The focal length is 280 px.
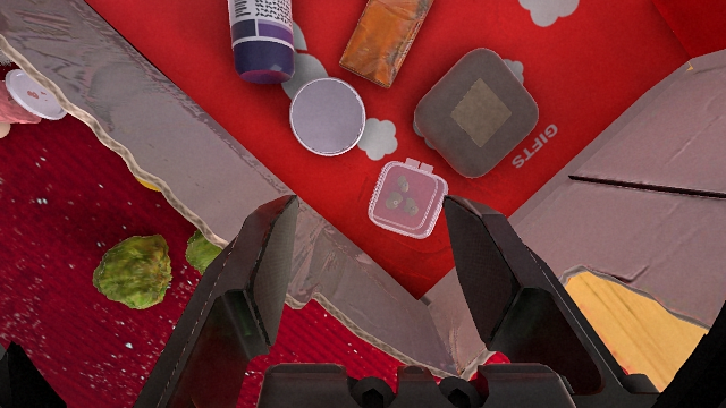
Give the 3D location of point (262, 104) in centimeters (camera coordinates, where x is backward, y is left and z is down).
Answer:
(-14.7, 5.4, -5.3)

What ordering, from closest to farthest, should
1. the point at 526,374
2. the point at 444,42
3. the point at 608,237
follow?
1. the point at 526,374
2. the point at 608,237
3. the point at 444,42

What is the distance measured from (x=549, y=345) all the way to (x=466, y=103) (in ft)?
0.354

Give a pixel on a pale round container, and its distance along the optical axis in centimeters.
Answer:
[339, 127], 13.8 centimeters

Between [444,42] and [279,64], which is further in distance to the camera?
[444,42]

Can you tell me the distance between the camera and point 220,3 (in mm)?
137

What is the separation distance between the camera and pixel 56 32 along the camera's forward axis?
114 mm

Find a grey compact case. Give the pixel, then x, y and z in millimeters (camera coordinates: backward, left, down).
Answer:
(478,130), at (-135, -56, -36)

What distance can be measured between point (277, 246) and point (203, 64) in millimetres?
120

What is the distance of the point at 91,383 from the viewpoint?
0.181 meters

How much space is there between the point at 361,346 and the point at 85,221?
183 mm

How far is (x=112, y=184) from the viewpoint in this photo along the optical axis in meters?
0.157

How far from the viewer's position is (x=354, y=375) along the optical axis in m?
0.189

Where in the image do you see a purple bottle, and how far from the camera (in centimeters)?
[260,33], 11.7 centimeters

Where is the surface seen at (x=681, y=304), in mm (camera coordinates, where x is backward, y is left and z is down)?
(-85, -98, 31)

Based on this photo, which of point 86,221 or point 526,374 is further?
point 86,221

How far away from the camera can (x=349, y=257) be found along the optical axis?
6.07 inches

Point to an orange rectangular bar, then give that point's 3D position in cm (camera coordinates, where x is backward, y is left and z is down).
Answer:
(385, 42), at (-13.9, -1.1, -8.2)

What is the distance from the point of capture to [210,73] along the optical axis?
143mm

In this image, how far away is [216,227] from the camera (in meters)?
0.115

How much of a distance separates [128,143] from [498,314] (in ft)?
0.459
